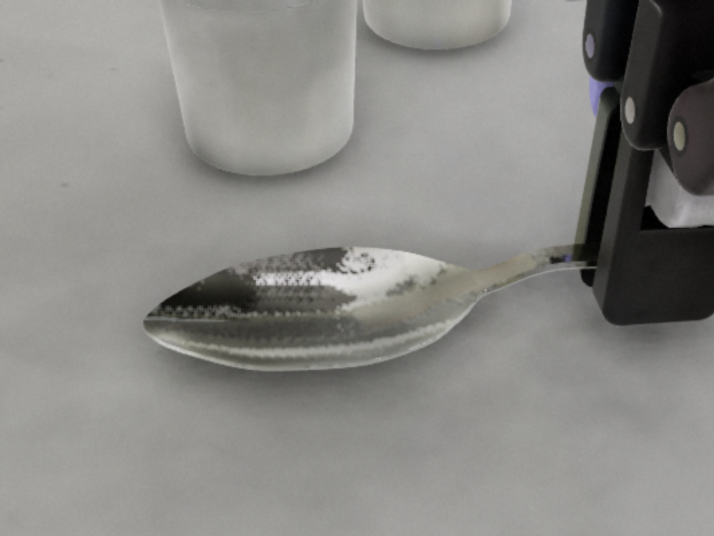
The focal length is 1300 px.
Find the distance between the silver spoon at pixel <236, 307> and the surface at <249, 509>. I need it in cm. Looks like 4.0 cm.
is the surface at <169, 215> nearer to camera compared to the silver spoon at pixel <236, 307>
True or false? false
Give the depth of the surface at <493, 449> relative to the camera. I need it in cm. 21.3 cm from the camera.
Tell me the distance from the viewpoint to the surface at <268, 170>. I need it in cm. That's 27.6 cm.
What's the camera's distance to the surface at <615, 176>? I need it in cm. Roughly 21.1 cm from the viewpoint.
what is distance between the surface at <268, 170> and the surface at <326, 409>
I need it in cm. 7.2 cm
